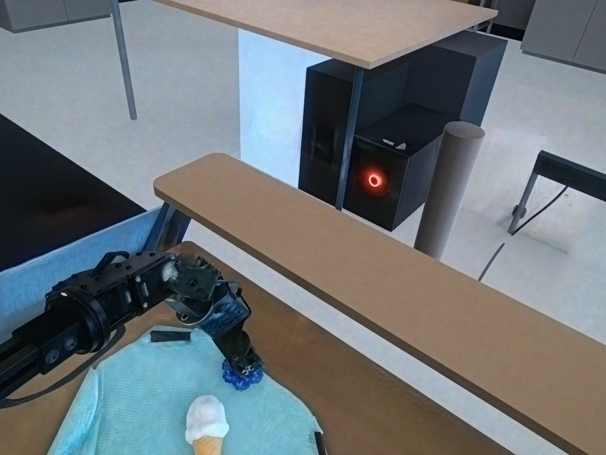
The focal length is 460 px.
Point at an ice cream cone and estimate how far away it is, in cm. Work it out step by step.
Pixel: (203, 440)
Opposite edges: (186, 425), (228, 425)
Apparent size = 228 - 186 = 42 px
Real size: about 4.1 cm
Distance from the camera = focal length * real size / apparent size = 460 * 4.1 / 42 = 44.9 cm
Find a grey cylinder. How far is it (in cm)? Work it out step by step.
Pixel: (467, 146)
Opposite edges: (429, 183), (464, 195)
Apparent size = sqrt((464 - 429)^2 + (195 - 183)^2) = 37 px
Real size: about 11.4 cm
Distance from the camera = focal length * real size / apparent size = 460 * 11.4 / 37 = 141.7 cm
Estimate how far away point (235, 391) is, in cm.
52.0
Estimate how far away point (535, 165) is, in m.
1.93
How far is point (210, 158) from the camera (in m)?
0.68
